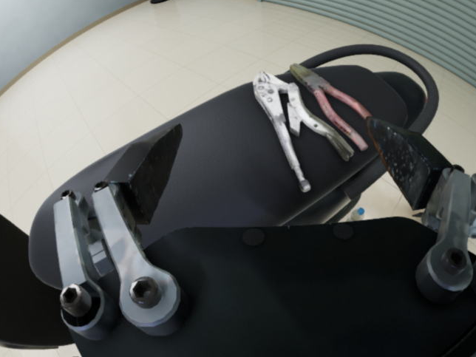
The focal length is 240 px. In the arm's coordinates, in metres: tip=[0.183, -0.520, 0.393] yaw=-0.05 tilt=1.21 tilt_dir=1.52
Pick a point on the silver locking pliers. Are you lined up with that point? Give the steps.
Silver locking pliers: pixel (270, 90)
Going straight down, the gripper lands at: (270, 255)
Error right in the picture ≈ 0.009 m
Error up in the picture ≈ 0.196 m
Picture right, in the arm's axes = (cos(yaw), sin(yaw)) = (cos(-0.05), sin(-0.05)) = (0.999, -0.050)
Picture up, in the arm's axes = (-sin(yaw), cos(yaw)) = (0.050, 0.999)
Move = error right * picture right + error up * picture up = 0.009 * (0.999, -0.050) + 0.196 * (0.050, 0.999) = (0.019, 0.195) m
Target = tip + move = (0.183, -0.520) + (0.019, 0.195) = (0.202, -0.325) m
Distance to move = sqrt(0.019^2 + 0.195^2) = 0.196 m
Lined up (within 0.02 m)? 0.196 >= 0.02, so no
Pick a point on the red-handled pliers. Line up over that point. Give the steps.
Red-handled pliers: pixel (311, 77)
Going straight down, the gripper lands at: (270, 255)
Error right in the picture ≈ 0.079 m
Error up in the picture ≈ 0.229 m
Picture right, in the arm's axes = (cos(yaw), sin(yaw)) = (cos(-0.05), sin(-0.05)) = (0.999, -0.050)
Picture up, in the arm's axes = (-sin(yaw), cos(yaw)) = (0.050, 0.999)
Move = error right * picture right + error up * picture up = 0.079 * (0.999, -0.050) + 0.229 * (0.050, 0.999) = (0.090, 0.225) m
Target = tip + move = (0.183, -0.520) + (0.090, 0.225) = (0.273, -0.295) m
Distance to move = sqrt(0.090^2 + 0.225^2) = 0.242 m
Lined up before moving (within 0.02 m)? 0.242 >= 0.02, so no
